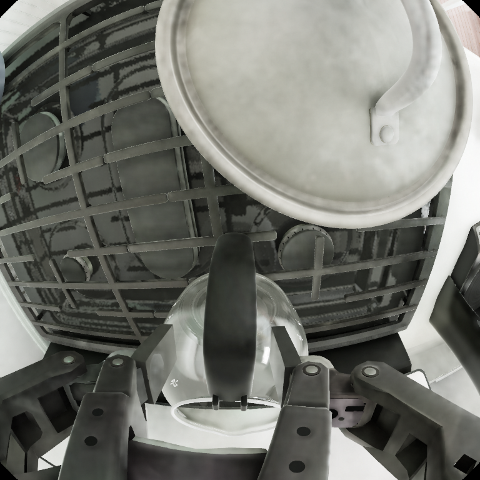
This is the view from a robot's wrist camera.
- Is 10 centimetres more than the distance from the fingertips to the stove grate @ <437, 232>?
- no
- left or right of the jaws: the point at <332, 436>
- right
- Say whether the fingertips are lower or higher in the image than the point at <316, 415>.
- higher
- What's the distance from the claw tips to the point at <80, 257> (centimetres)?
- about 30.5 centimetres
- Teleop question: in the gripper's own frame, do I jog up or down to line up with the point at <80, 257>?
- up
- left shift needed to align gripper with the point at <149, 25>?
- yes
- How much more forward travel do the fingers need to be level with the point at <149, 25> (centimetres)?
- about 6.2 centimetres
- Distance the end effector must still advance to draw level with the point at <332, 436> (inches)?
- about 3.0 inches
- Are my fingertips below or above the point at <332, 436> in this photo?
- above
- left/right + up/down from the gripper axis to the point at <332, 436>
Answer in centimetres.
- 12.6 centimetres to the right, 20.0 centimetres down
